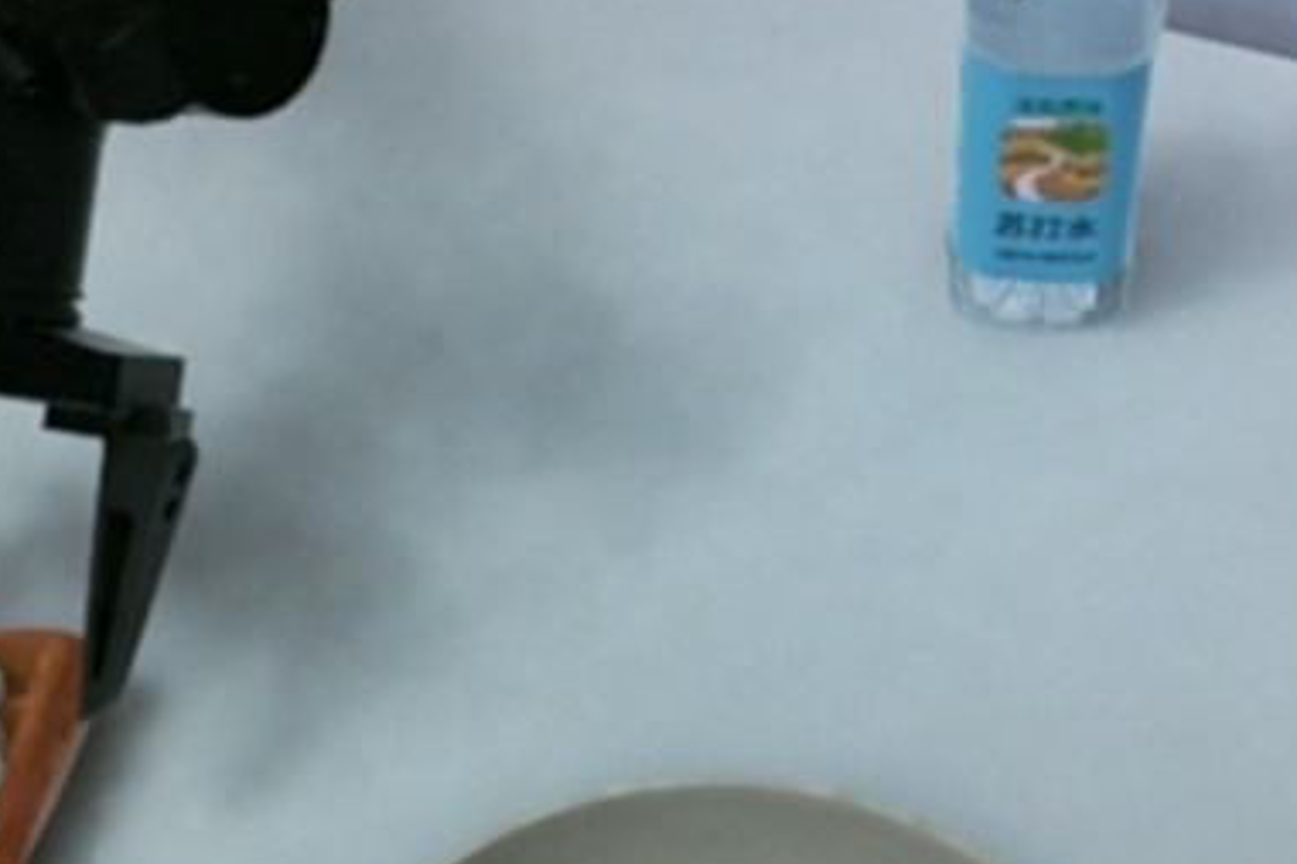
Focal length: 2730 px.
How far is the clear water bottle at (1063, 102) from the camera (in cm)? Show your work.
True size ≈ 5.5 cm
Opposite edges: (955, 97), (1146, 107)
Size in the image = √((1146 − 955)² + (107 − 97)²) = 191 px
Distance = focal length × true size / size in the image = 2730 × 5.5 / 191 = 78.6 cm
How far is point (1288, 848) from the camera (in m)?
0.71
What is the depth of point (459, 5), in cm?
100.3
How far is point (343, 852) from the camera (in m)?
0.73
